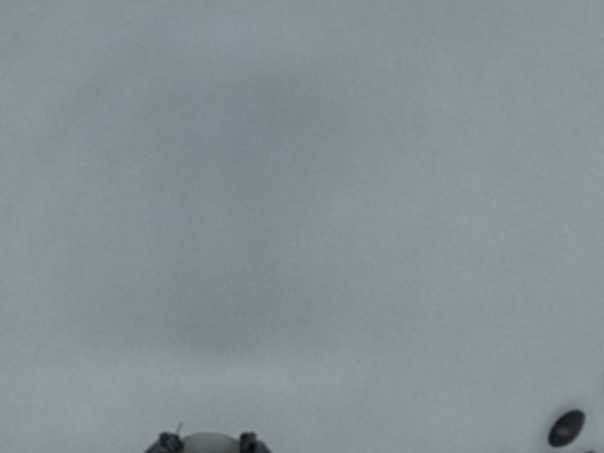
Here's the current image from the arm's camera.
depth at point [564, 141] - 12 cm
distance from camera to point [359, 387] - 14 cm
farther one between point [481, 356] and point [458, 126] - point [481, 356]
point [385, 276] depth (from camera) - 13 cm
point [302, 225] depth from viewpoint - 12 cm
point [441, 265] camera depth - 13 cm
